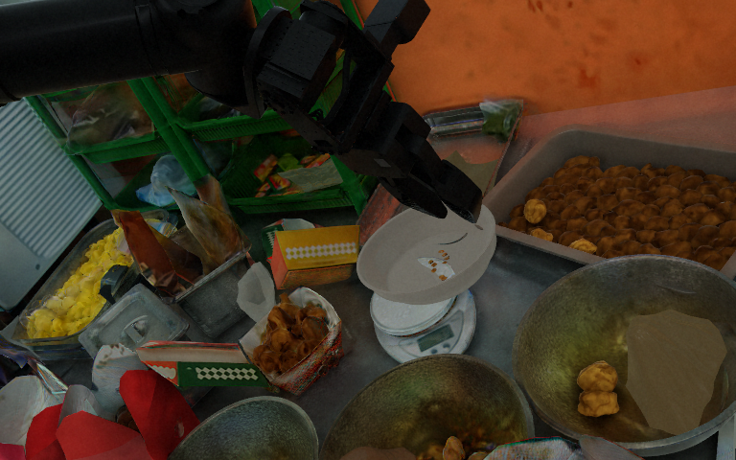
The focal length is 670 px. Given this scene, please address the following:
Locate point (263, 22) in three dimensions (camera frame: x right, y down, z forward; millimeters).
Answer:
(-84, -166, 539)

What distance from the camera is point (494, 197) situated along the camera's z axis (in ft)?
2.72

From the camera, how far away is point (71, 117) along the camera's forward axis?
129.1cm

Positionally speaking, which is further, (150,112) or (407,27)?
(150,112)

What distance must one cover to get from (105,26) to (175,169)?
2.029 ft

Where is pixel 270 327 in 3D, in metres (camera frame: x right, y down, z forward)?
(-0.116, 0.116, 0.799)

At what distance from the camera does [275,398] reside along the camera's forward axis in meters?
0.69

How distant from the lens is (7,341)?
91.5 cm

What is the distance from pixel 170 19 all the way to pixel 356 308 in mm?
452

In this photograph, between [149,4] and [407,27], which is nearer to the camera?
[149,4]

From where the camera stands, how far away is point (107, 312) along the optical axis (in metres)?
0.91

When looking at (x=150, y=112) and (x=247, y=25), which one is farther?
(x=150, y=112)

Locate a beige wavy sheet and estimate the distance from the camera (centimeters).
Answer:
(695,351), 53.6 centimeters

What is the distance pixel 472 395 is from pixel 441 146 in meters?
0.51

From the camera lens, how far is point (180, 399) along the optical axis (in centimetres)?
74.5

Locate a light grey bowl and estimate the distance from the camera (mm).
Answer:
(383, 258), 825 mm

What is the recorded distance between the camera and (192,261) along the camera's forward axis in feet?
3.12

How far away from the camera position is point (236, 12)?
532 millimetres

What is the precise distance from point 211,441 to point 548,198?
0.48 meters
